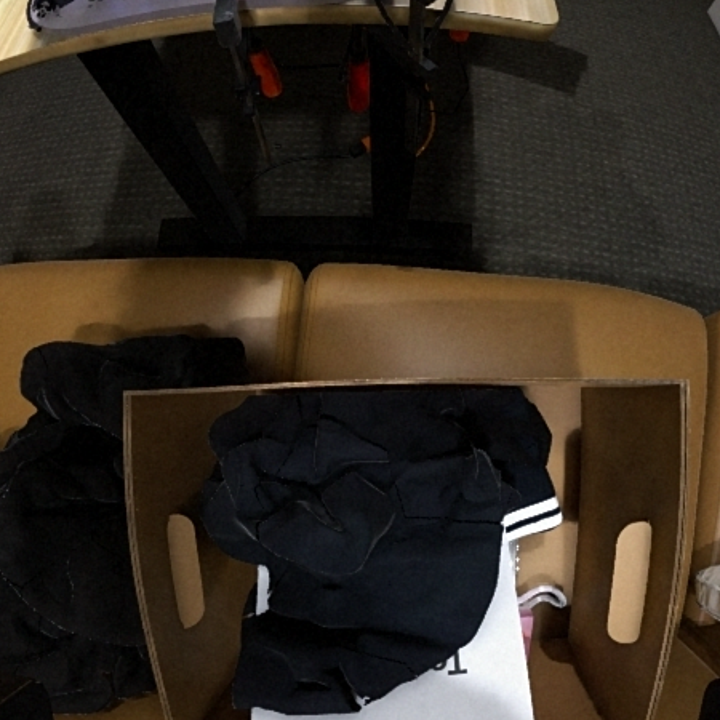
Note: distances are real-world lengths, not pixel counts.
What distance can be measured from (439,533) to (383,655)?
0.361ft

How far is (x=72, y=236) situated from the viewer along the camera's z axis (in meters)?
1.155

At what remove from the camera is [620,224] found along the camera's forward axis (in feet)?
3.662

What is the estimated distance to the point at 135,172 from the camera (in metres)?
1.183

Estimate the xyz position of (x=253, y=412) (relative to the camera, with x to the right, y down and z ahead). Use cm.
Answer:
(-8.9, 4.3, 40.8)

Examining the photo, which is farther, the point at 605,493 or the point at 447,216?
the point at 447,216

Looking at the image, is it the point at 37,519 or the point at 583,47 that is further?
the point at 583,47

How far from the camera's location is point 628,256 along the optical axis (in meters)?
1.099

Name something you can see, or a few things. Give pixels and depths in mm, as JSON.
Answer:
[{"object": "white flat box", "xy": [471, 700], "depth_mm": 317}, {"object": "dark clothing", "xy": [426, 520], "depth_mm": 388}]

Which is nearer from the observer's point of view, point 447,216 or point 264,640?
point 264,640

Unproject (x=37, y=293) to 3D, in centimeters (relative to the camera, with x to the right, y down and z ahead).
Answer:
(-47.6, -10.4, 62.9)

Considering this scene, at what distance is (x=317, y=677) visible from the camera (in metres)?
0.337

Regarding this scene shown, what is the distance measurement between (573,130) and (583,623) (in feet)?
3.972

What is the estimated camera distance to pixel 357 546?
1.059ft

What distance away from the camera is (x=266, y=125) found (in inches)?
46.99

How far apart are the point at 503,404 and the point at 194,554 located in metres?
0.314

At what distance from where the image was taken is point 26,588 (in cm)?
33.1

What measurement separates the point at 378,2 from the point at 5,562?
1.867 ft
